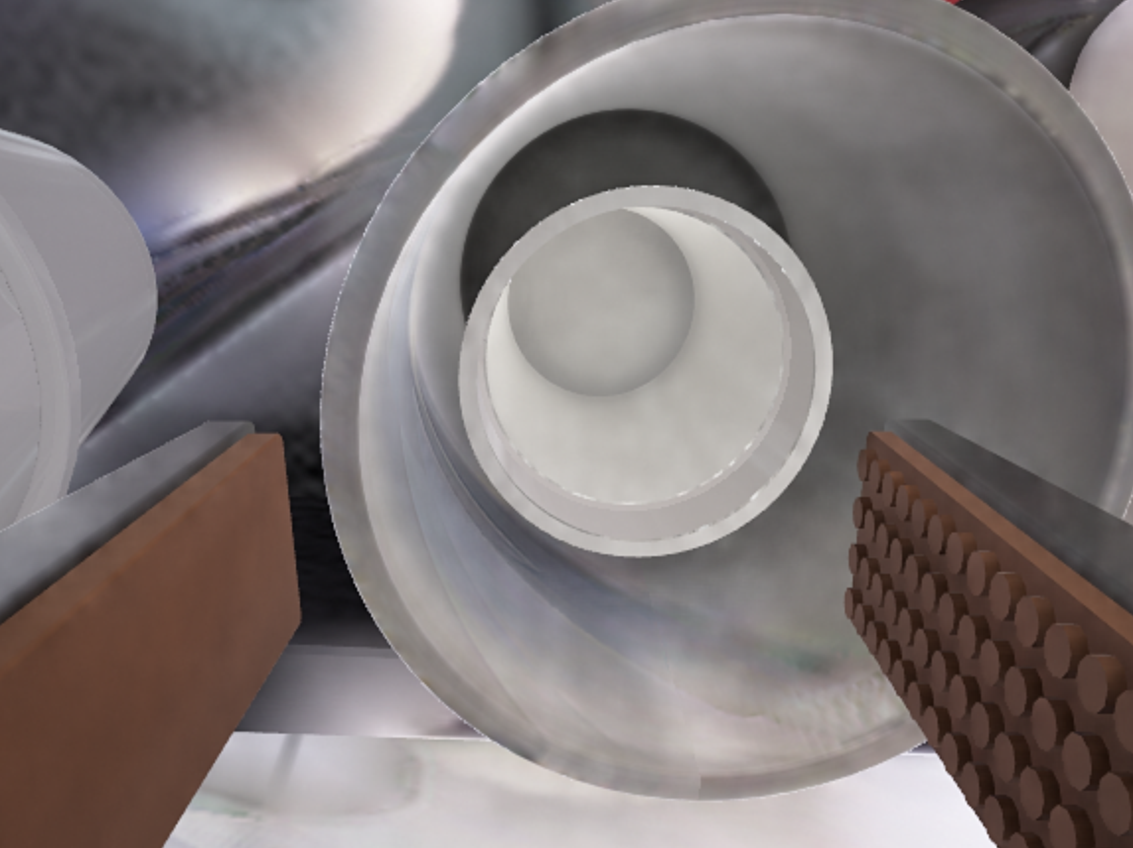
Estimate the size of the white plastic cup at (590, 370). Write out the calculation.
Physical size ~ 7.0 cm
Opposite edges: (460, 370), (832, 370)
Size in pixels = 832 - 460 = 372 px
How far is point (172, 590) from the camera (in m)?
0.068
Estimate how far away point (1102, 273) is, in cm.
13.6
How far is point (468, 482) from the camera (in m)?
0.206
